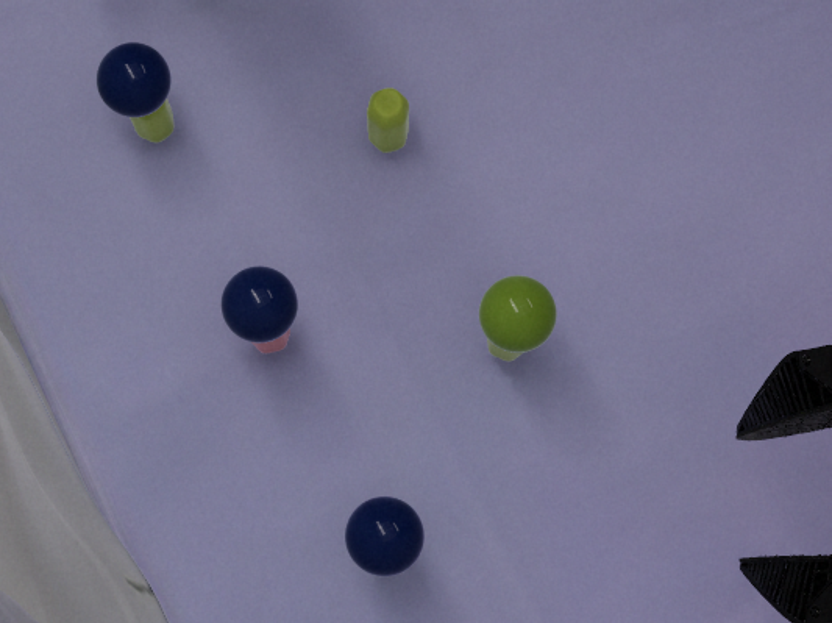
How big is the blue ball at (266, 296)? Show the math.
Actual span: about 3.4 cm
Opposite edges: (232, 331), (287, 277)
Apparent span = sqrt((287 - 232)^2 + (331 - 277)^2) = 77 px
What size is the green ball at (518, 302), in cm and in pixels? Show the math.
Actual span: about 3.5 cm
Opposite edges: (518, 274), (518, 352)
Apparent span = 352 - 274 = 78 px
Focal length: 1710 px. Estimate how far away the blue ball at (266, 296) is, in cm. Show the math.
Distance from the camera = focal length * actual span / apparent span = 1710 * 3.4 / 77 = 75.5 cm
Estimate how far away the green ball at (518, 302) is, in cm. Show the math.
Distance from the camera = focal length * actual span / apparent span = 1710 * 3.5 / 78 = 76.7 cm
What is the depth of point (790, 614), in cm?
65.7
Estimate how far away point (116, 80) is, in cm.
78.3
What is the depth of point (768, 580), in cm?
67.3
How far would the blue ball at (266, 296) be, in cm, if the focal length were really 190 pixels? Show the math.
Distance from the camera = focal length * actual span / apparent span = 190 * 3.4 / 77 = 8.4 cm
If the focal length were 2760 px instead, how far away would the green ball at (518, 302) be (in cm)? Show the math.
Distance from the camera = focal length * actual span / apparent span = 2760 * 3.5 / 78 = 123.8 cm
